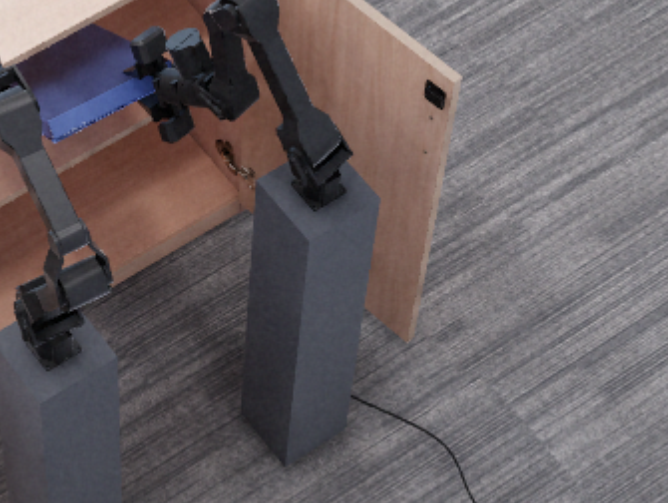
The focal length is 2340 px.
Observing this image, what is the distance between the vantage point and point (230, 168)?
14.557ft

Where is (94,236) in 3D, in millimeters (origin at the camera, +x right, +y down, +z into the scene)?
(-456, -29, 4441)

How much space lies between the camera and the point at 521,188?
4.651 meters

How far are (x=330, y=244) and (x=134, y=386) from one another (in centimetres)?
80.2

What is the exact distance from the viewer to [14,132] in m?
3.093

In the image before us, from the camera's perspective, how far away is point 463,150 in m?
4.691

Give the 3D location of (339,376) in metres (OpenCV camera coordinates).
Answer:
(0.011, 0.220, 4.125)

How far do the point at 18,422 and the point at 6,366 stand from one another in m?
0.150

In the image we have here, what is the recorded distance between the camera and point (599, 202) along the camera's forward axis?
15.239 feet

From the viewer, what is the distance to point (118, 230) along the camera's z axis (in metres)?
4.452

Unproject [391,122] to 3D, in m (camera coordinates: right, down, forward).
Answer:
(0.096, -0.214, 3.915)

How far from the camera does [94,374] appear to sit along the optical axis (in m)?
3.495

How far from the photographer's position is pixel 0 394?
362.7 centimetres

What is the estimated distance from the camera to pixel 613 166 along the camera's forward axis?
469.3cm
